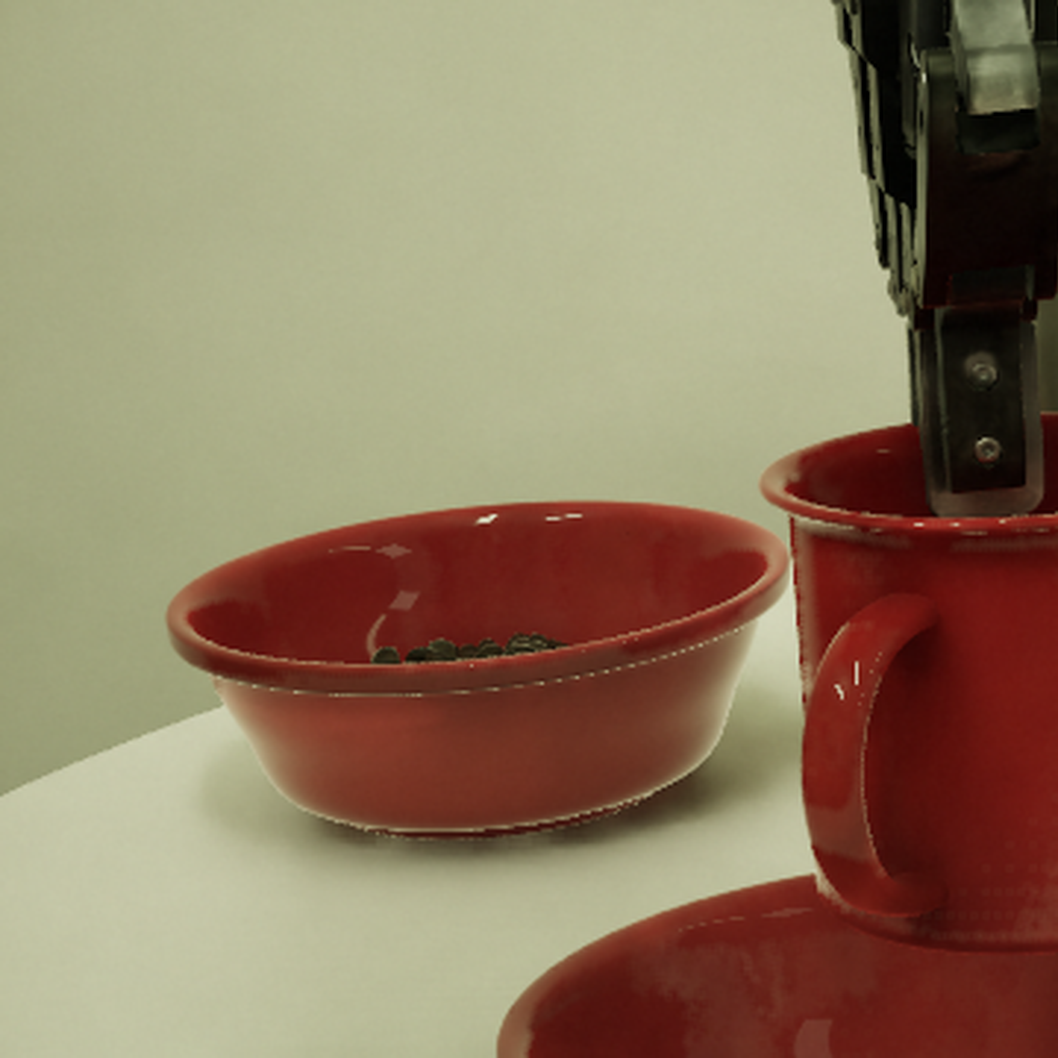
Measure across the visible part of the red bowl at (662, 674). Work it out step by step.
Actual span ≈ 13.7 cm
Edges: (217, 695), (751, 647)
Span in the image = sqrt((751 - 217)^2 + (695 - 647)^2) = 536 px
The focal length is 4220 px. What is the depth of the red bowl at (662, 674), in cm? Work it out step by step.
Distance = focal length * actual span / span in the image = 4220 * 13.7 / 536 = 107.9 cm
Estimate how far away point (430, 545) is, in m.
1.181
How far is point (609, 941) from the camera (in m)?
0.831
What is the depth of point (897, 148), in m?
0.777
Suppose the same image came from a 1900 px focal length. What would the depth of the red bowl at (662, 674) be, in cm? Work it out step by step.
Distance = focal length * actual span / span in the image = 1900 * 13.7 / 536 = 48.6 cm
